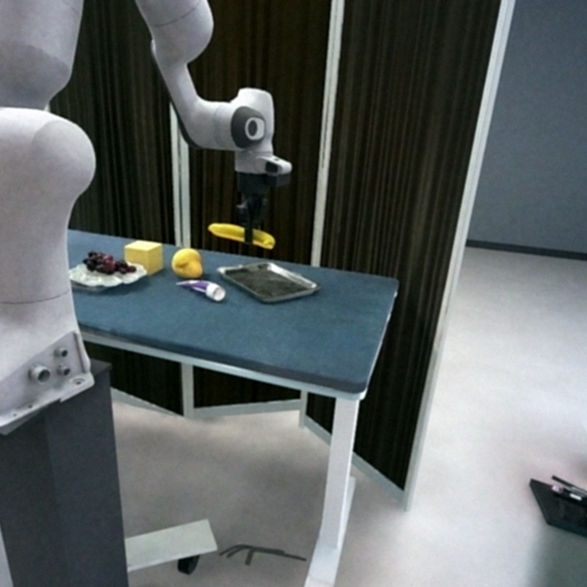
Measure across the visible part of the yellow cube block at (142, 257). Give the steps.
True span ~ 9.5 cm
Edges: (124, 258), (162, 257)
Span in the image = sqrt((162 - 124)**2 + (258 - 257)**2) = 38 px
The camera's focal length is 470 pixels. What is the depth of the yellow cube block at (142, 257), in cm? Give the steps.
Distance from the camera = focal length * true span / span in the image = 470 * 9.5 / 38 = 117.5 cm
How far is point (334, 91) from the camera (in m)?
1.386
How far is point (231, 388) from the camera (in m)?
1.803
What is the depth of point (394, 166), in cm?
127.7
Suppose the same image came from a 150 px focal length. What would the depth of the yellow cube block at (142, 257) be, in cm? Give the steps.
Distance from the camera = focal length * true span / span in the image = 150 * 9.5 / 38 = 37.5 cm
